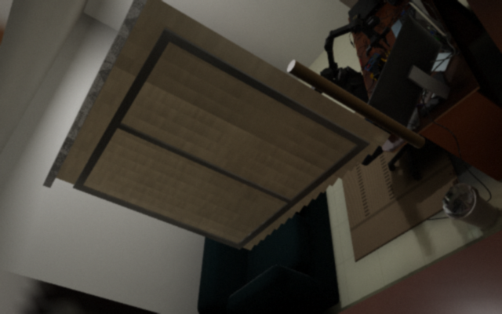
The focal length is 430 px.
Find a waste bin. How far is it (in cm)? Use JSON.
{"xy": [455, 206], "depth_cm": 256.0}
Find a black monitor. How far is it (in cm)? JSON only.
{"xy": [395, 104], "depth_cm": 215.1}
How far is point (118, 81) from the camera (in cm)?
188.7
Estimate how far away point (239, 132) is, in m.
2.11
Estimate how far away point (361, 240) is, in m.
3.41
